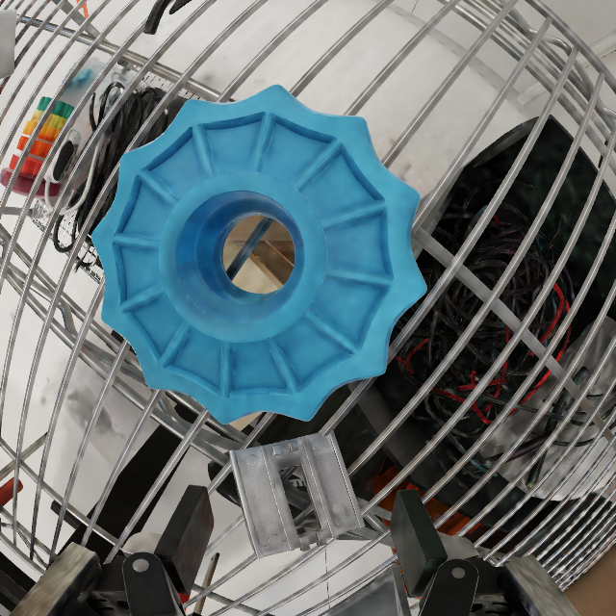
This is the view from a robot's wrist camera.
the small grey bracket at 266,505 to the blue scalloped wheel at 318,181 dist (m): 0.097
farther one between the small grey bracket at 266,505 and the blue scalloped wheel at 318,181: small grey bracket
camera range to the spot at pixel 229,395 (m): 0.072
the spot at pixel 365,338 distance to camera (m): 0.069
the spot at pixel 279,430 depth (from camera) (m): 0.449
